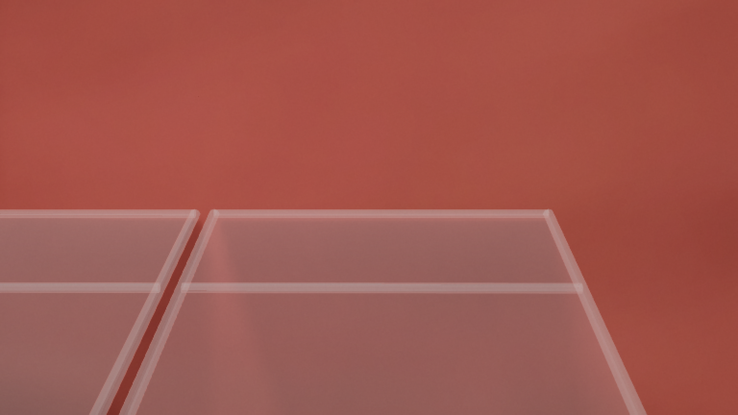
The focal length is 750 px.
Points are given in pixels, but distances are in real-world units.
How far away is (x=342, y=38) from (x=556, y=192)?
0.208 ft

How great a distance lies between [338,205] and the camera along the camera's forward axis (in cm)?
17.5

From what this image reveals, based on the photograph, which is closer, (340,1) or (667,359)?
(667,359)

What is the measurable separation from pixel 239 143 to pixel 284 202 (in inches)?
0.71

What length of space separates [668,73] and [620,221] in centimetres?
3.9

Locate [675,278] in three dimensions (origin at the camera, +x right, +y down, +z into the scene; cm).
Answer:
(6.9, 1.6, 17.0)

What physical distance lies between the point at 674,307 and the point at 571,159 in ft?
0.133

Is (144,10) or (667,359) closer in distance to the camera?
(667,359)

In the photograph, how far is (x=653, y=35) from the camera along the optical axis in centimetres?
18.3

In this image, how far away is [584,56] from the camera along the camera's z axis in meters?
0.182

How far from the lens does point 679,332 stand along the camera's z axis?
0.168 meters

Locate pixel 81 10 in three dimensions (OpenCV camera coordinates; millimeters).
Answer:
(-71, -49, 187)

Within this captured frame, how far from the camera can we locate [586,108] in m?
0.180

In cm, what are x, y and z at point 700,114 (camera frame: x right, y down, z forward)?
(7.8, -2.2, 17.9)

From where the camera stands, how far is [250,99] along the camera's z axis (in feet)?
0.594

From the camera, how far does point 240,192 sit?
0.176 meters

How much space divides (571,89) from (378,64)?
47 millimetres

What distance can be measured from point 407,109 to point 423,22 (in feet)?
0.075

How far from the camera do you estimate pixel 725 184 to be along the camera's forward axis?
0.175 metres

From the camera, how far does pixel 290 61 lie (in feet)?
0.601
